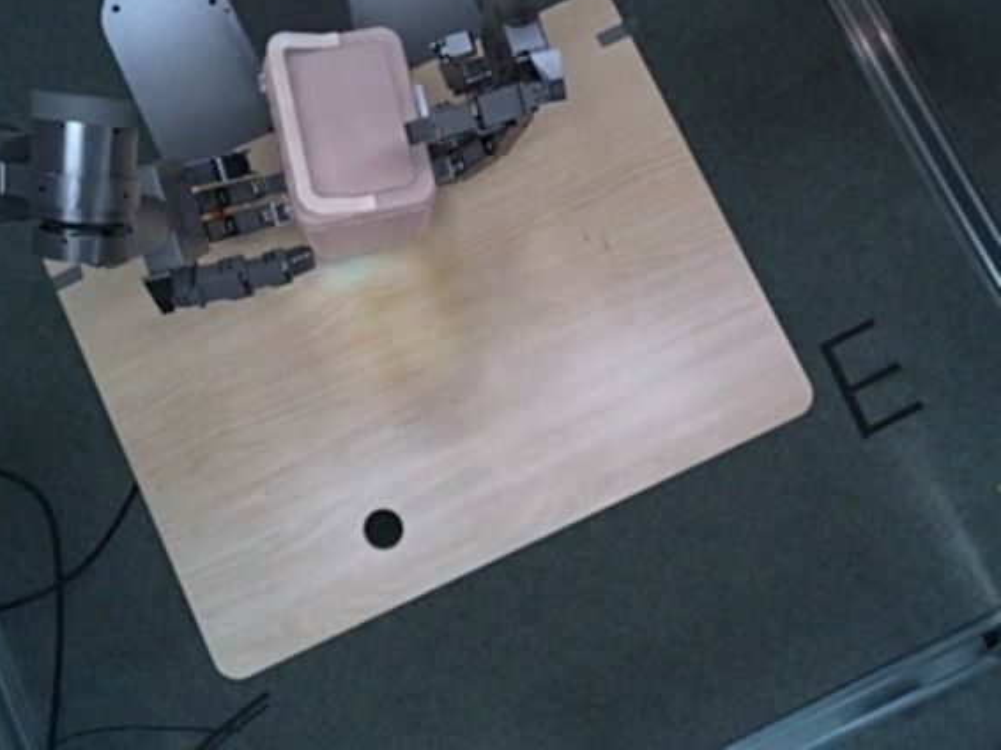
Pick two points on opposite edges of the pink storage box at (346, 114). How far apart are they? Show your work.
Actual size ≈ 24.5 cm
Edges: (330, 33), (374, 249)
Size in pixels = √((374 - 330)² + (249 - 33)²) = 220 px
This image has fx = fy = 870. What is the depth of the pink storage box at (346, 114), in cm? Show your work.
Depth = focal length × actual size / size in pixels = 870 × 24.5 / 220 = 96.9 cm
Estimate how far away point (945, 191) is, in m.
1.66
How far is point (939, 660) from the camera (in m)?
1.56
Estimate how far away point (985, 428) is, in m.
1.63
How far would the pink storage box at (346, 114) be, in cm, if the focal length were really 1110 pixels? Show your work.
Depth = focal length × actual size / size in pixels = 1110 × 24.5 / 220 = 123.6 cm
